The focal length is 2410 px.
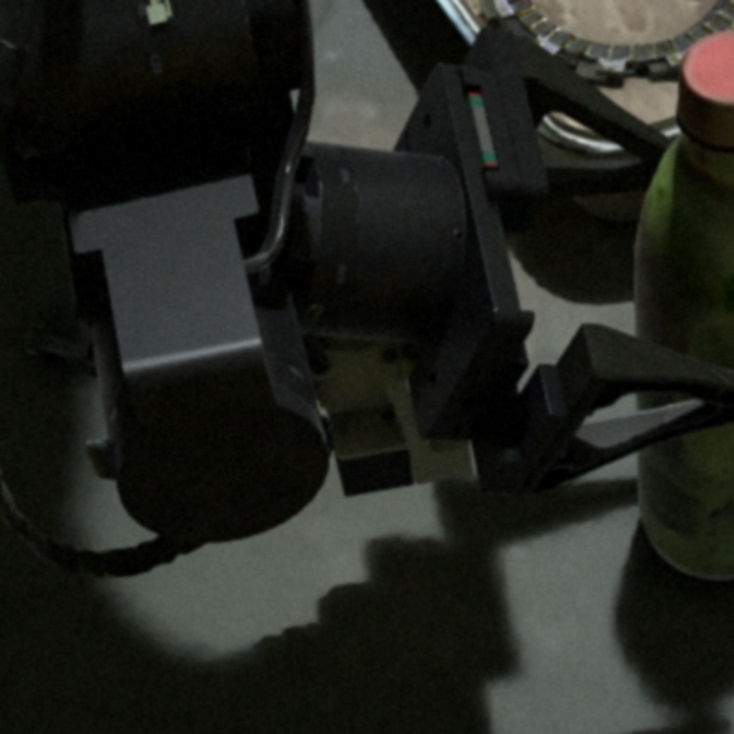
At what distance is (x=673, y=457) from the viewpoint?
0.802m

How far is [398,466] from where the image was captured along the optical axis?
31.52 inches

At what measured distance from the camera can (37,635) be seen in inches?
34.68

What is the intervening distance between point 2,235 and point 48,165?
337 mm

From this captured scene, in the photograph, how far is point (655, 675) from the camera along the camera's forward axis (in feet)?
2.765

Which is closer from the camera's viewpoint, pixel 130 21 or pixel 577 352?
pixel 130 21

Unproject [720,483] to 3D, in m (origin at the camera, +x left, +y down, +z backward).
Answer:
(-0.119, 0.039, -0.805)

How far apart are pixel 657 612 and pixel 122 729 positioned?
19.5 centimetres

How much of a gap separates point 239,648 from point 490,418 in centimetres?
18.8

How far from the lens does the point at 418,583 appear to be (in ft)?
2.874

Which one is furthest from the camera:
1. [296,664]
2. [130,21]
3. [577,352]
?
[296,664]

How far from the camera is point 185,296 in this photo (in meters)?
0.624

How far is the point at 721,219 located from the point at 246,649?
26.2 cm

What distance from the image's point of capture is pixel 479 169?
0.714 metres

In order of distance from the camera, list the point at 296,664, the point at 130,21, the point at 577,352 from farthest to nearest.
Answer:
the point at 296,664 → the point at 577,352 → the point at 130,21

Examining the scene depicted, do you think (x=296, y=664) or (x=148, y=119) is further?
(x=296, y=664)

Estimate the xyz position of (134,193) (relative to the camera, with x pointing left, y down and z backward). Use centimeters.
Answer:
(6.2, -4.7, -65.2)

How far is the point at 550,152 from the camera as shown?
37.54 inches

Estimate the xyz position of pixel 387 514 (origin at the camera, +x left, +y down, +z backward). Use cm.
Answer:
(-0.8, 5.5, -89.5)

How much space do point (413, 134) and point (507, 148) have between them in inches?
1.67

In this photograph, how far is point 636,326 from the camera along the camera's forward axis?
77.4 centimetres

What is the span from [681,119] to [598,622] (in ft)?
0.756
